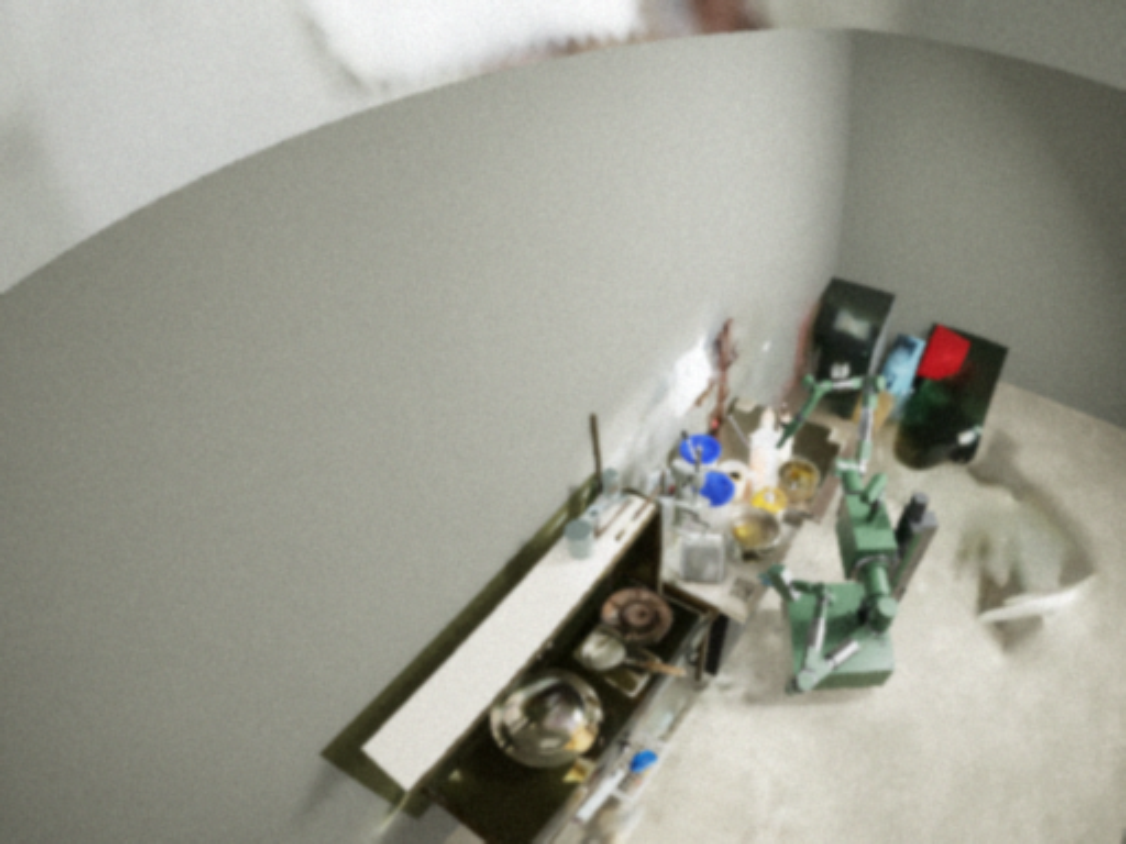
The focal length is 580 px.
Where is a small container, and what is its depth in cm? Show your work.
Pixel: (579, 546)
Endpoints: (576, 519), (582, 560)
Apparent size = sqrt((582 - 576)**2 + (560 - 519)**2) = 41 px
Real size ~ 12.9 cm
Depth = focal length * real size / apparent size = 580 * 12.9 / 41 = 182.5 cm
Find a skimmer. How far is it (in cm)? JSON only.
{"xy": [612, 656], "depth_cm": 194.2}
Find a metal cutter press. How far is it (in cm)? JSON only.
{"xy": [696, 500], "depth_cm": 212.3}
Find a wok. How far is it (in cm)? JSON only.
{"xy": [561, 730], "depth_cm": 165.2}
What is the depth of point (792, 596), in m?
1.946
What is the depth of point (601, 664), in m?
1.909
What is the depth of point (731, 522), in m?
2.350
